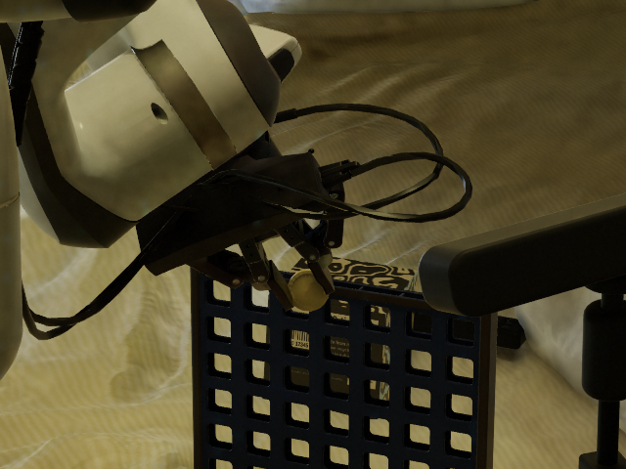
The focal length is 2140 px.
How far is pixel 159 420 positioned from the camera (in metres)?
1.942

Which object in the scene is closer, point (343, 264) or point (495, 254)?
point (495, 254)

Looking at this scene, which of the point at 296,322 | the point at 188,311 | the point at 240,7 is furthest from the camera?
the point at 240,7

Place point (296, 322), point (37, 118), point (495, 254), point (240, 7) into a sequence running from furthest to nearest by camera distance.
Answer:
1. point (240, 7)
2. point (296, 322)
3. point (37, 118)
4. point (495, 254)

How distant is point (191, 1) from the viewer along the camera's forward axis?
1.390 metres

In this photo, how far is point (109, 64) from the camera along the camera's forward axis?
1.375 meters

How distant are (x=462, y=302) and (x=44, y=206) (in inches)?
19.20

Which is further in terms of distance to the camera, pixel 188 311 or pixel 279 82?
pixel 188 311

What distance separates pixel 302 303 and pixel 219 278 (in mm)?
79

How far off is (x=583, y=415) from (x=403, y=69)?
35.01 inches

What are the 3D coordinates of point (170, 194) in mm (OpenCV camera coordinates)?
(-92, -25, 1381)

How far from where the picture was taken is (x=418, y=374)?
1.699m

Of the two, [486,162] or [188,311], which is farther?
[486,162]

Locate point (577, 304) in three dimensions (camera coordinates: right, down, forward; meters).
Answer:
(0.258, 0.068, 2.088)

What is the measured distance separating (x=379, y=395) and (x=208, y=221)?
58.4 centimetres

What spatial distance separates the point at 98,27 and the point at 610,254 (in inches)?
14.61

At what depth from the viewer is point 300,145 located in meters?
2.560

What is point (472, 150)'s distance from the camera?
2545 mm

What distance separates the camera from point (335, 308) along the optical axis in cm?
199.3

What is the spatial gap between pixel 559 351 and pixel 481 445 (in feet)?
1.400

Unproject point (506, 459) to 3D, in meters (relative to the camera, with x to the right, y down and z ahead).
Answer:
(0.174, 0.203, 1.924)

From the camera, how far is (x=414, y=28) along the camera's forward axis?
10.047 feet

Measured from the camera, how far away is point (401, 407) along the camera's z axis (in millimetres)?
1700
